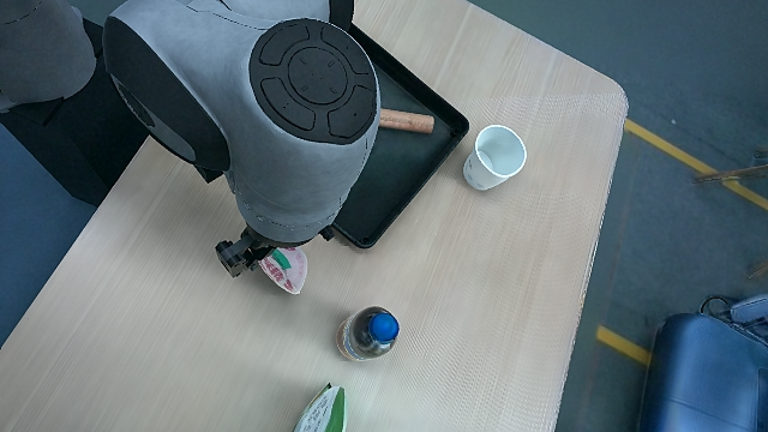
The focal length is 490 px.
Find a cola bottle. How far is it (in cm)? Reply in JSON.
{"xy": [355, 349], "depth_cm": 58.0}
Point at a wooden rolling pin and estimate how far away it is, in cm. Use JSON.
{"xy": [396, 119], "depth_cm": 76.4}
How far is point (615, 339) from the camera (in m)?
1.600
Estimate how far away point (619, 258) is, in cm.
170.1
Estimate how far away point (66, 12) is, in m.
0.637
